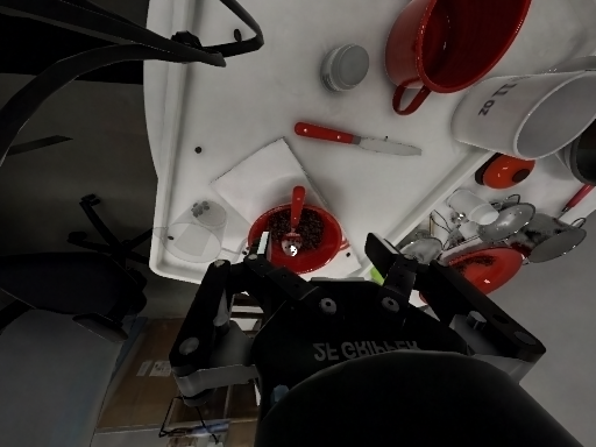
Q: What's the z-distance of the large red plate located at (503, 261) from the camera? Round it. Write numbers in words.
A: forty-eight centimetres
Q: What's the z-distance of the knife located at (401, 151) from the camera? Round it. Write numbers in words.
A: twenty-nine centimetres
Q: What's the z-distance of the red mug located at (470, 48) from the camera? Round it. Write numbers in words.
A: nineteen centimetres
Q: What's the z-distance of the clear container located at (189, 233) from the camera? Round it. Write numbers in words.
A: thirty-two centimetres
